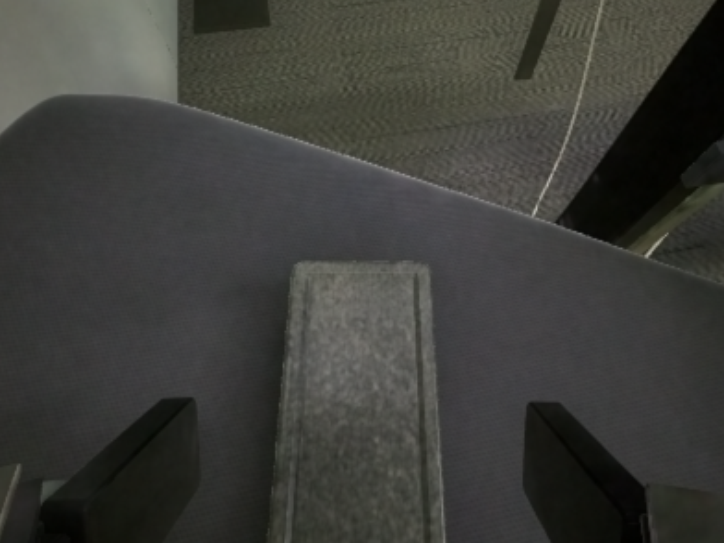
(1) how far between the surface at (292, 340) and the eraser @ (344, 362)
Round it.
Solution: The distance is about 2 centimetres.
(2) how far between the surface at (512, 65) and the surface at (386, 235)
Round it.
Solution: The distance is about 135 centimetres.
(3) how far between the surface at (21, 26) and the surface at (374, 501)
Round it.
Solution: The distance is about 79 centimetres.
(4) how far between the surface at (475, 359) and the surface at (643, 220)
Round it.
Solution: The distance is about 37 centimetres.
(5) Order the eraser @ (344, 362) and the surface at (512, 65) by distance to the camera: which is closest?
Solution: The eraser @ (344, 362) is closest.
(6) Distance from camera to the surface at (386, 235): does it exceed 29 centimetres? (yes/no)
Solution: No.
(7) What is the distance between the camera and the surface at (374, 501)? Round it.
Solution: The surface at (374, 501) sits about 12 centimetres away.
